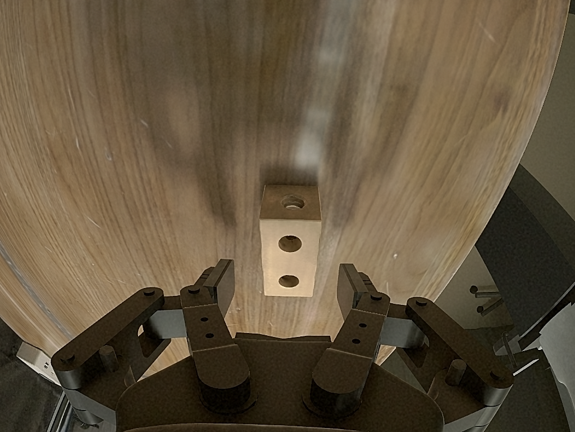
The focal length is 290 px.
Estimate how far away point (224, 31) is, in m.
0.11
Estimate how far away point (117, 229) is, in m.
0.18
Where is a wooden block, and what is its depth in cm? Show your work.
Pixel: (282, 207)
Edge pixels: (260, 240), (319, 241)
Span in pixels = √((319 - 260)² + (241 - 240)²) = 59 px
Actual span ≈ 2.9 cm
Depth = focal length × actual span / span in pixels = 290 × 2.9 / 59 = 14.3 cm
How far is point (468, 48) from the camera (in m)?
0.10
